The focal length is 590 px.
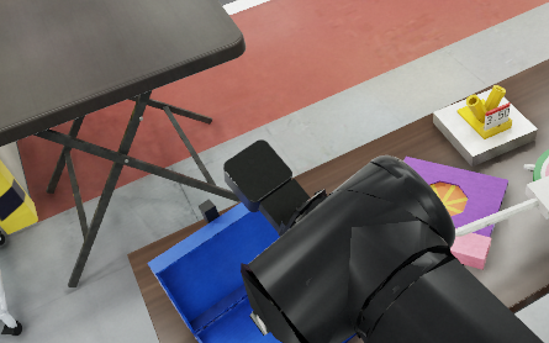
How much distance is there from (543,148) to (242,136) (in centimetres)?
160.3

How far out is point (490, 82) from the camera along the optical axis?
228.3cm

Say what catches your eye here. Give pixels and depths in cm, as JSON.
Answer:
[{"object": "plinth", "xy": [505, 141], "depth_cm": 80.9}, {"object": "folding table", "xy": [1, 78], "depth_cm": 153.0}, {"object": "holder", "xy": [466, 112], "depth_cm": 85.6}]

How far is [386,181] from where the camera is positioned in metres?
0.340

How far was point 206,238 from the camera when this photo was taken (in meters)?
0.639

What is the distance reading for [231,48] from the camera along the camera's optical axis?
4.818ft

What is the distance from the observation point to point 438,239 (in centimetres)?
32.8

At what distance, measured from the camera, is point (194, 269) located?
0.674 meters

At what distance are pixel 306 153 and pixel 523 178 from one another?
1433 mm

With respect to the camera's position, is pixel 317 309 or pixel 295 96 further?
pixel 295 96

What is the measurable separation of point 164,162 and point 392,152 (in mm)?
1556

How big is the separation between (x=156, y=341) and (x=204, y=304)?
1.143m

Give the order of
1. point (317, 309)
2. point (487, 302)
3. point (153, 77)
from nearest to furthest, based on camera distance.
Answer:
point (487, 302)
point (317, 309)
point (153, 77)

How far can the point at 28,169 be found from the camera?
2.421 meters

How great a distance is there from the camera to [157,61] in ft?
4.822

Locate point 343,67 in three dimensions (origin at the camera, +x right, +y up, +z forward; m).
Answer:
(0.297, 0.446, 2.517)

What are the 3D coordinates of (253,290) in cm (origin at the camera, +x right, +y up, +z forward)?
(-1.2, -6.7, 33.3)

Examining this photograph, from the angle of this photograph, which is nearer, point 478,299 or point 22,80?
point 478,299
